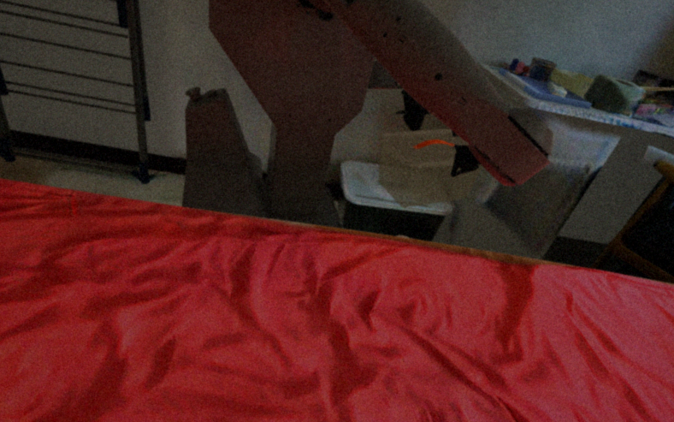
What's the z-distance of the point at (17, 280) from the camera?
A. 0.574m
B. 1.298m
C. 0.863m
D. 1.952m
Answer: A
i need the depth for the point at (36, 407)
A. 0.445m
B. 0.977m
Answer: A
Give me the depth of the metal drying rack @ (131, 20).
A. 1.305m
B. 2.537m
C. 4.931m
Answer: A
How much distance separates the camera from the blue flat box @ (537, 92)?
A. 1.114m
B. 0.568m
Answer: A
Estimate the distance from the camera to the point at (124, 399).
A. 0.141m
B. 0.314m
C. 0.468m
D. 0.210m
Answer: C
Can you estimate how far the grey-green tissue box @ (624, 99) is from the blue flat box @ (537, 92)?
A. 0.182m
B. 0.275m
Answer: B
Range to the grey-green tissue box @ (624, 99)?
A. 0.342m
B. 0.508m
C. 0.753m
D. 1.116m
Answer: D
